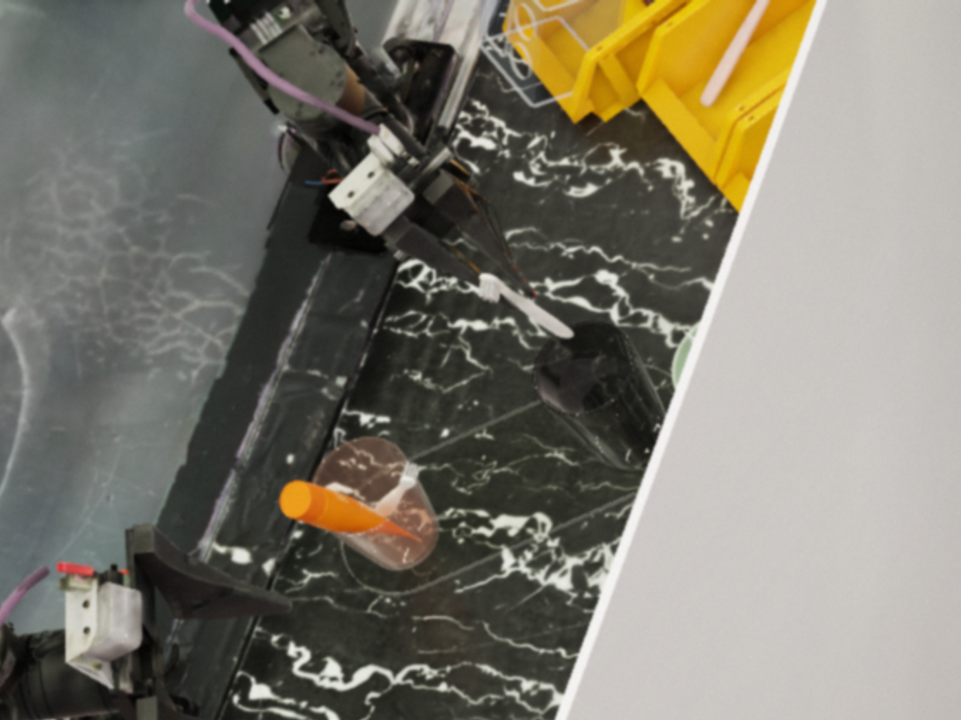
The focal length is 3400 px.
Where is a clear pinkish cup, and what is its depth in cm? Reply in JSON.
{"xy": [415, 510], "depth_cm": 259.2}
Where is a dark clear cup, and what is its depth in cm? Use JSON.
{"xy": [588, 387], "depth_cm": 260.0}
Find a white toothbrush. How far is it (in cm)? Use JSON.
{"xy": [557, 327], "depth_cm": 249.9}
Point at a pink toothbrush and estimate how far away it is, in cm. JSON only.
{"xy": [726, 69], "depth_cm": 273.1}
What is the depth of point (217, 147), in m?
2.931
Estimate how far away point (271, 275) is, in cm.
284.3
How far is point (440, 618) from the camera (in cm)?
262.8
